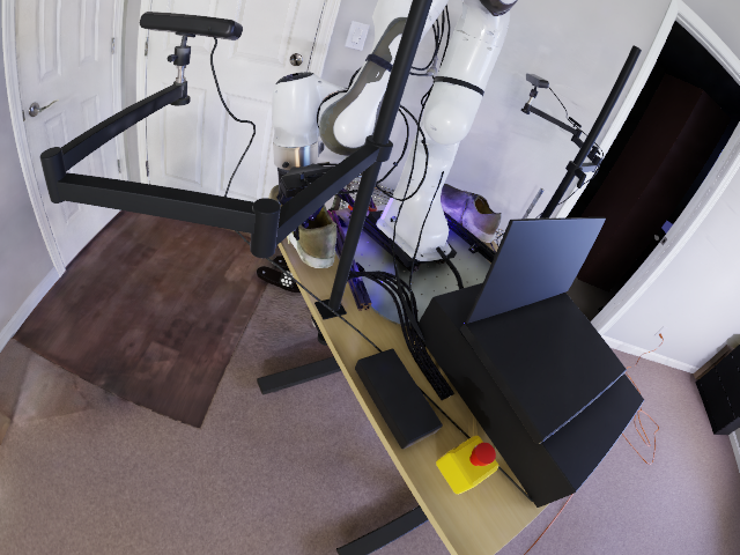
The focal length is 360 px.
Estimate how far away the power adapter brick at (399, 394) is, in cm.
65.0
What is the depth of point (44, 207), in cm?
119.3
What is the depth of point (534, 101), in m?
1.332
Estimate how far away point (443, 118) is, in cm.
65.2
